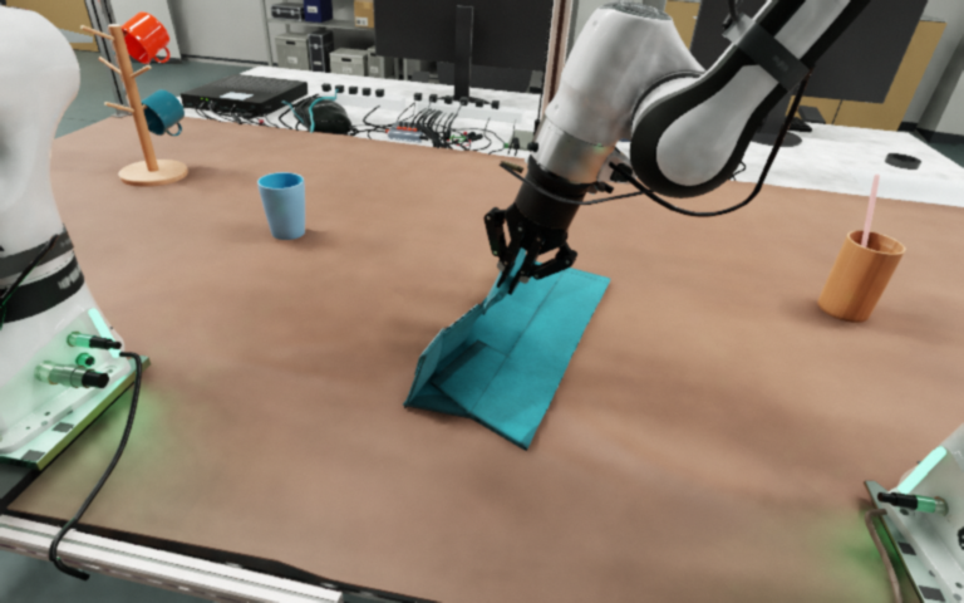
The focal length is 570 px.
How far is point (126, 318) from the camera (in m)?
0.81
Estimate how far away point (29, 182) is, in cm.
56.6
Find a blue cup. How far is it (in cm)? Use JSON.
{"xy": [285, 205], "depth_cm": 99.4}
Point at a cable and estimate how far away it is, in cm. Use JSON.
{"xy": [883, 552], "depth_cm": 54.4}
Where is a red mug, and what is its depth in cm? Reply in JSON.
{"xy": [149, 32], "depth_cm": 112.0}
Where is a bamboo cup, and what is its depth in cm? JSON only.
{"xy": [857, 284], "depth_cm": 88.2}
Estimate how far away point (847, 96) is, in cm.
172.0
